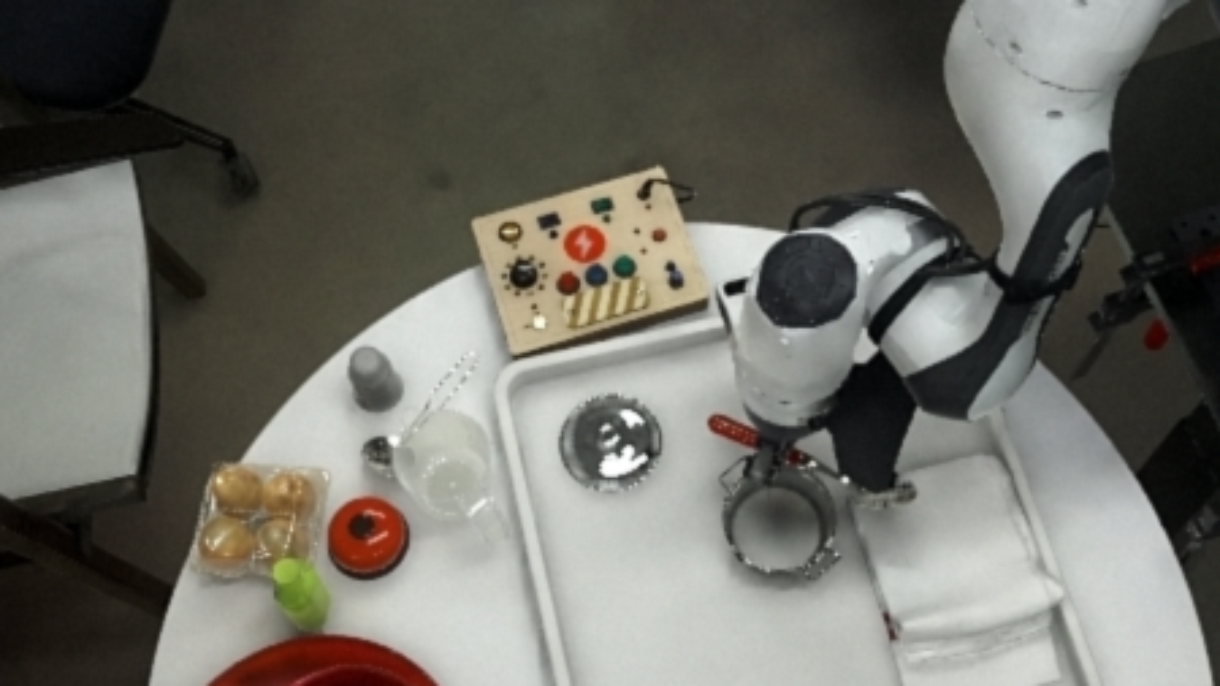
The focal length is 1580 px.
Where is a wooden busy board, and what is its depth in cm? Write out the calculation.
Location: (597, 231)
Edge pixels: (491, 293), (688, 236)
Apparent size = √((688 − 491)² + (293 − 236)²) = 205 px
Physical size ≈ 19.5 cm
Depth = focal length × physical size ÷ apparent size = 1580 × 19.5 ÷ 205 = 150.3 cm
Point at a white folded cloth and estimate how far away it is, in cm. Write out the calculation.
Location: (958, 557)
Edge pixels: (878, 609), (1042, 561)
Apparent size = √((1042 − 878)² + (609 − 561)²) = 171 px
Physical size ≈ 15.0 cm
Depth = focal length × physical size ÷ apparent size = 1580 × 15.0 ÷ 171 = 138.6 cm
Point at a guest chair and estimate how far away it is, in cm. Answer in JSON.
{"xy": [9, 272], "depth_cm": 187.3}
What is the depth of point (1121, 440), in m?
2.256
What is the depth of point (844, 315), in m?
1.079
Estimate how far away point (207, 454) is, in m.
2.192
